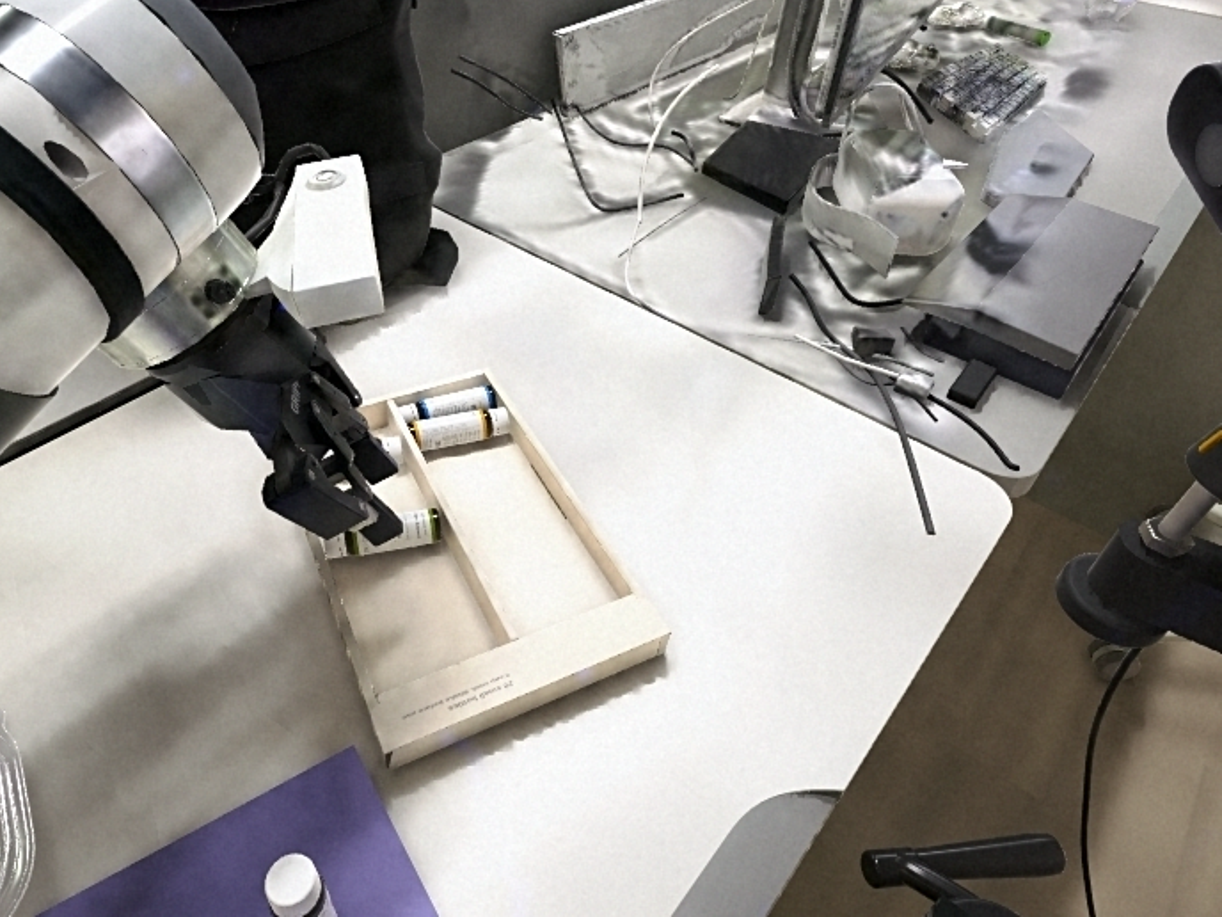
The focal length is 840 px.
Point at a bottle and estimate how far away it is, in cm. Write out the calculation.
Location: (457, 425)
Edge pixels: (413, 437), (491, 422)
Apparent size = sqrt((491 - 413)^2 + (437 - 422)^2) = 79 px
Actual size ≈ 6.2 cm
Distance = focal length * actual size / apparent size = 840 * 6.2 / 79 = 65.9 cm
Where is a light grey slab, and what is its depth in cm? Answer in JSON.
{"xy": [1036, 143], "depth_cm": 111.8}
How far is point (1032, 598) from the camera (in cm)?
145.2
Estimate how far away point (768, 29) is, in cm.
150.8
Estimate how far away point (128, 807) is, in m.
0.447
